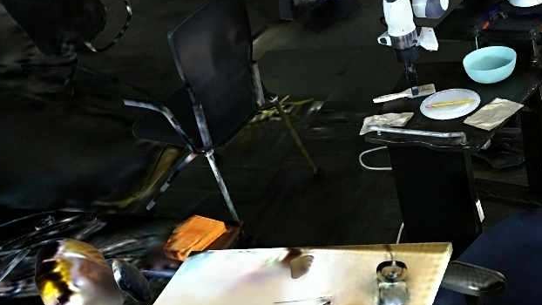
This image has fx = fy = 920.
Distance (point (69, 243), the crumpled paper towel at (484, 118)) (m) = 1.30
the black chair at (206, 120) to point (348, 285) dist (m) = 1.58
depth at the paint brush at (429, 88) (m) = 3.05
distance camera to the white plate at (445, 110) (m) = 2.90
front-most of the rounded multicoloured container at (67, 268), the teal bowl at (497, 63) = rounded multicoloured container
camera-to-black chair at (206, 120) distance (m) = 3.68
the crumpled paper towel at (484, 118) depth estimate (m) = 2.82
point (447, 97) z distance from camera (m) = 2.97
